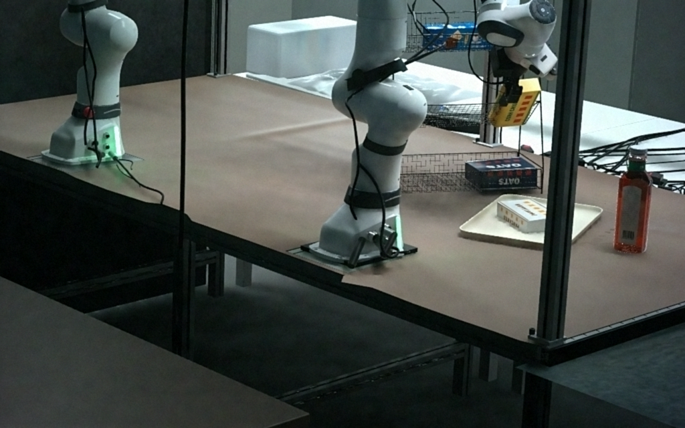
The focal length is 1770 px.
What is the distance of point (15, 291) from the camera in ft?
11.975

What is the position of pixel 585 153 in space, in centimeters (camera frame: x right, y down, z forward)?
(69.2, -17.2, 502.5)

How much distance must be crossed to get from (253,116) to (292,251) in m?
1.359

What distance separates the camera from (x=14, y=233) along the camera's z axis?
5.450 meters

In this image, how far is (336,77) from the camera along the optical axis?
5751mm

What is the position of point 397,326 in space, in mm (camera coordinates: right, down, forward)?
(177, 366, 5736)

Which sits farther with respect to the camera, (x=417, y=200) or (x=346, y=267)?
(x=417, y=200)

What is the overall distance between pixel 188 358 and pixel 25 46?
1.406 m

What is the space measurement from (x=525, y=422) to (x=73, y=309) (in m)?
0.939

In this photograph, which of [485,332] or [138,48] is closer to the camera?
[485,332]

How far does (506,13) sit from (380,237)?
0.674 meters

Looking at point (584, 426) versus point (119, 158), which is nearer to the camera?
point (119, 158)

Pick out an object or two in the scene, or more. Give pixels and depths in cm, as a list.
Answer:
- white food box (510, 212): 422.5 cm
- black wire shelf (518, 155): 467.4 cm
- beverage bottle (633, 198): 401.7 cm

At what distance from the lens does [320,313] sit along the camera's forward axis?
5832 mm

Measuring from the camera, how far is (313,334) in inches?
221.59

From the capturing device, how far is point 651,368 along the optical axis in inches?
135.80

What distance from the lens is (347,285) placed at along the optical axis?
387.1 centimetres

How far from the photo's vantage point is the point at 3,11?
523.8cm
